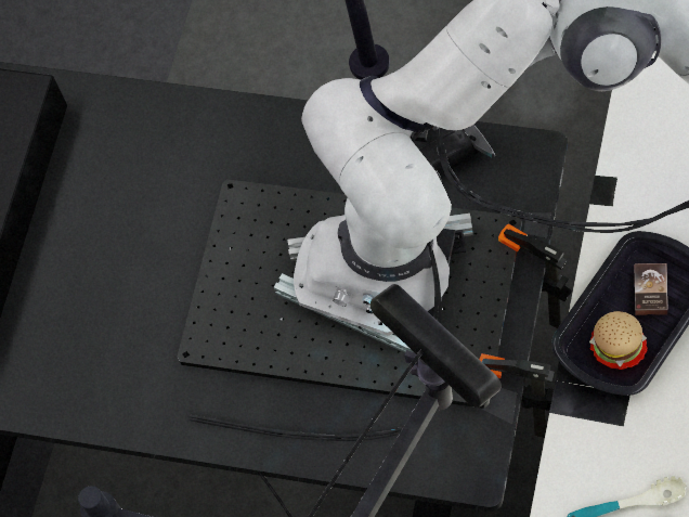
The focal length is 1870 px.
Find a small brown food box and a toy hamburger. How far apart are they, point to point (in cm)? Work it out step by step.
Small brown food box: pixel (645, 295), depth ≈ 269.1 cm
Toy hamburger: pixel (626, 340), depth ≈ 261.2 cm
Offset across the image ≈ 7.2 cm
Depth offset = 269.1 - 261.2 = 7.9 cm
Distance = sqrt(offset across the image^2 + depth offset^2) = sqrt(7.2^2 + 7.9^2) = 10.7 cm
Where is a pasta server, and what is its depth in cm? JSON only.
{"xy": [647, 499], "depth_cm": 256.8}
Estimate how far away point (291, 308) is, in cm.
272.1
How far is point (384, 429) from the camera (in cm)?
263.8
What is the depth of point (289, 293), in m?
2.704
